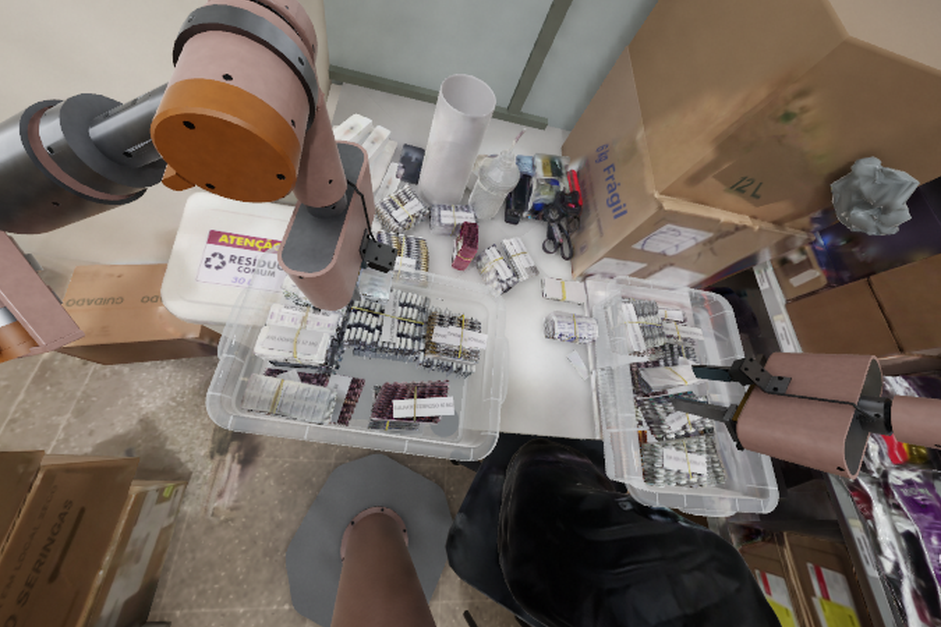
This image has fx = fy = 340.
**Question:** the tall white cylinder broader than 40 mm
**Answer:** yep

**Question:** Could you work out the distance between the crumpled grey sheet at 869,201 and the big cardboard box at 658,243?
**Answer:** 234 mm

**Question:** Range to the crumpled grey sheet at 869,201?
**Answer:** 437 mm

